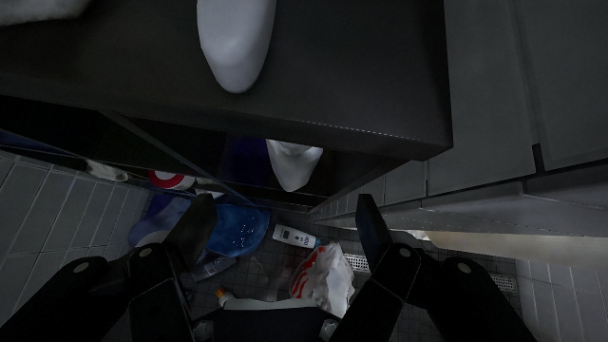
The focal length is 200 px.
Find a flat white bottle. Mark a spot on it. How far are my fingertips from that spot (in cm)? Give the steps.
Where the fingertips would meet: pixel (286, 194), depth ≈ 13.5 cm
Flat white bottle: pixel (292, 234), depth ≈ 94.1 cm
Ahead = object depth − fingertip depth = 94.1 − 13.5 = 80.6 cm
Right of the fingertips ≈ -4.4 cm
Down from the fingertips ≈ 27.9 cm
Total distance = √(ahead² + right² + down²) = √(80.6² + (-4.4)² + 27.9²) = 85.4 cm
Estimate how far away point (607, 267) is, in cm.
45.4
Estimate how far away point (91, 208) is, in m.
0.70
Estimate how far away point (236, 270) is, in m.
0.92
